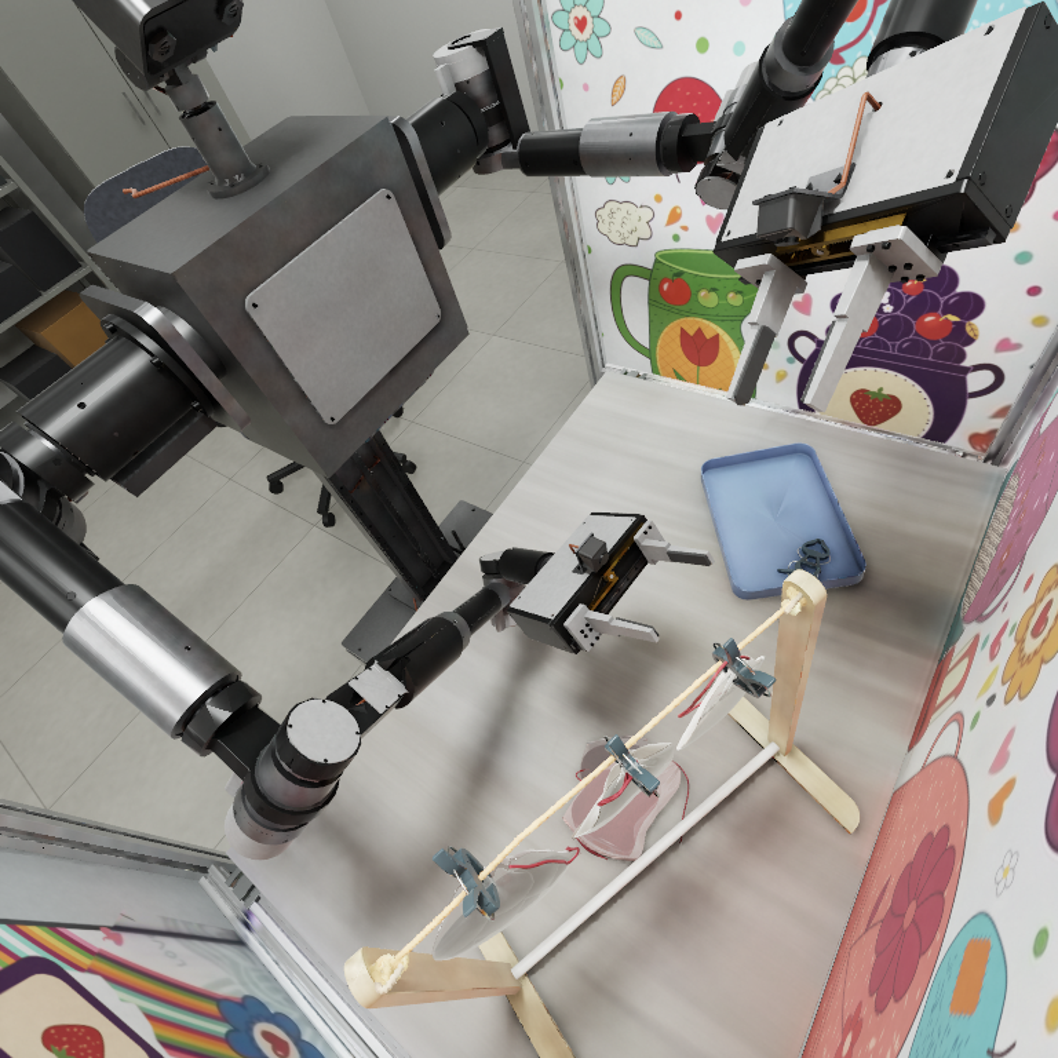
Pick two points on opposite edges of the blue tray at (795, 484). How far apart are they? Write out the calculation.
True size ≈ 19.7 cm
Opposite edges: (718, 539), (840, 505)
Size in pixels = √((840 − 718)² + (539 − 505)²) = 127 px
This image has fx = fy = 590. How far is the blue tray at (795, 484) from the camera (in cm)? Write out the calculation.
Depth = focal length × true size ÷ size in pixels = 590 × 19.7 ÷ 127 = 91.5 cm
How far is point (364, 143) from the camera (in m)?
0.626
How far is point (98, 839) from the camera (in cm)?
73.4
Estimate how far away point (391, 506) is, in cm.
122.5
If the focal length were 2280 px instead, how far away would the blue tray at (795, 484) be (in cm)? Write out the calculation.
Depth = focal length × true size ÷ size in pixels = 2280 × 19.7 ÷ 127 = 353.7 cm
